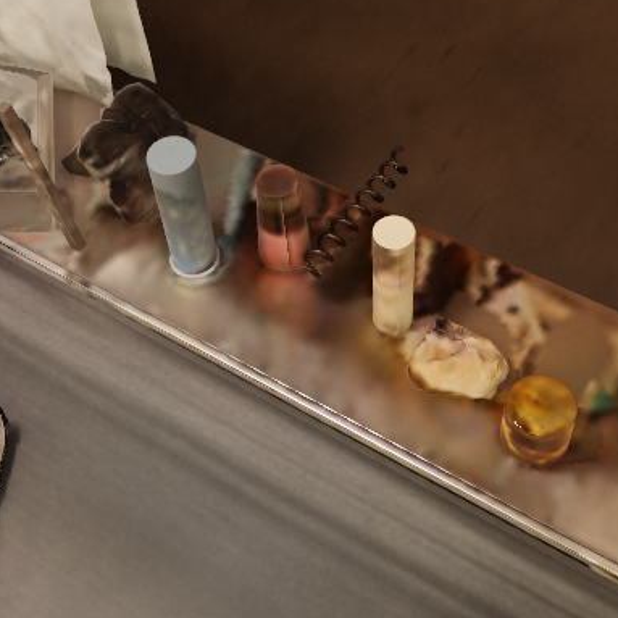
camera proximity the dark rag at (x=120, y=131) vs the spot at (x=341, y=613) ... the spot at (x=341, y=613)
sensor-to-spot at (x=609, y=405) distance ... 110.7cm
nearer to lens (the spot at (x=318, y=45) / the spot at (x=86, y=444)) ... the spot at (x=86, y=444)
